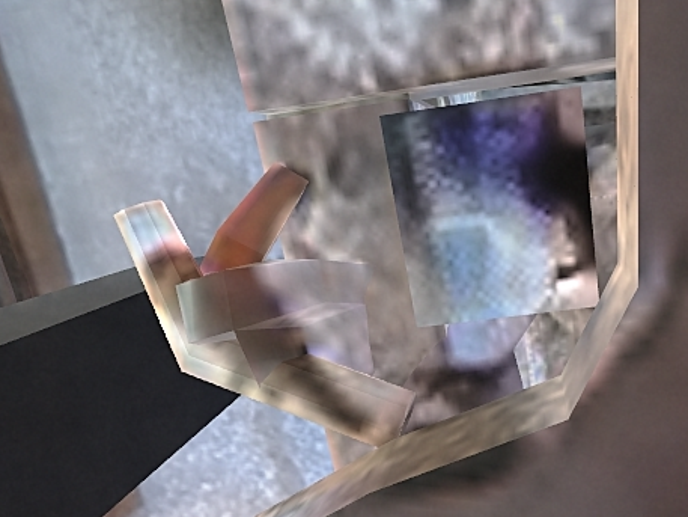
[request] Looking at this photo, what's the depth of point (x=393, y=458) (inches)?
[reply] 3.2 in from the camera.
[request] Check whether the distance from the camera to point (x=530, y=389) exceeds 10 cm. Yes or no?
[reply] no
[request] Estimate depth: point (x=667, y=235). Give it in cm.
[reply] 6.1 cm from the camera.
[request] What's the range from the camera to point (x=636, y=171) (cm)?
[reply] Estimated at 6.2 cm.
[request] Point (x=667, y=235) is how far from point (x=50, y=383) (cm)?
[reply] It's about 47.8 cm.
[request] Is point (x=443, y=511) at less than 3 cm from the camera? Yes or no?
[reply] no
